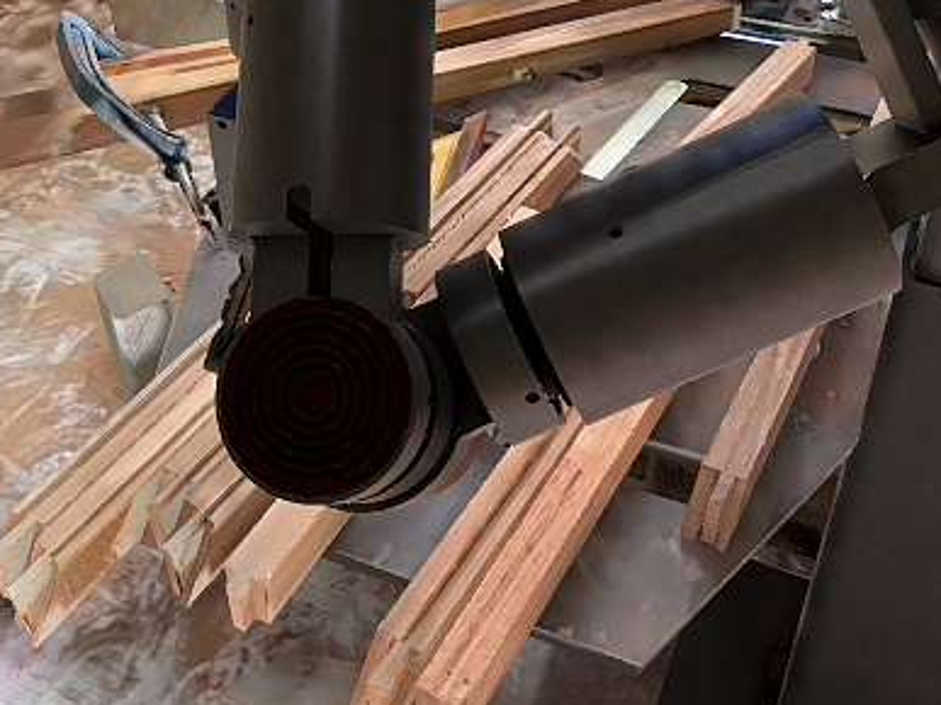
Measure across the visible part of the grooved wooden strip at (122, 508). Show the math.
Real span: about 4.3 cm
Edges: (95, 482), (143, 527)
Span in pixels = sqrt((143 - 95)^2 + (527 - 482)^2) = 66 px
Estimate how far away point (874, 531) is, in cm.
112.6
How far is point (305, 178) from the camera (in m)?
0.423
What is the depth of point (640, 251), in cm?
44.1
